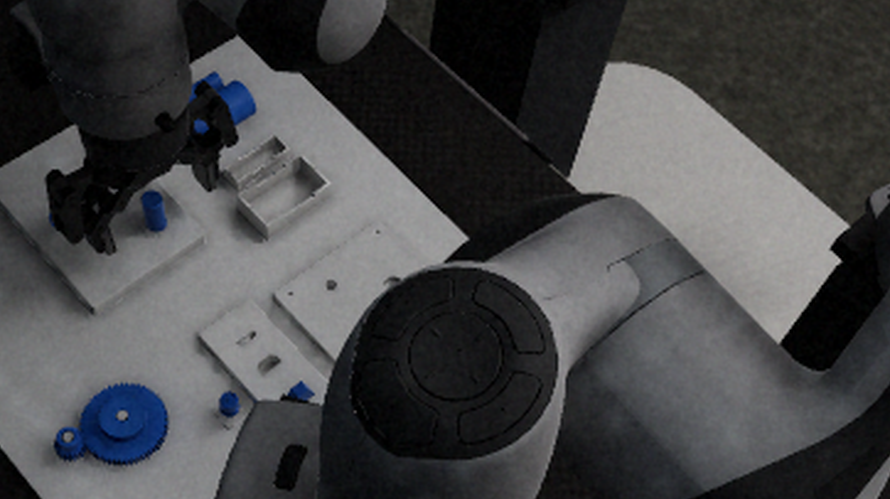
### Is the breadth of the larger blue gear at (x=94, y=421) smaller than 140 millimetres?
yes

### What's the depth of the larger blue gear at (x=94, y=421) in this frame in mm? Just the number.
915

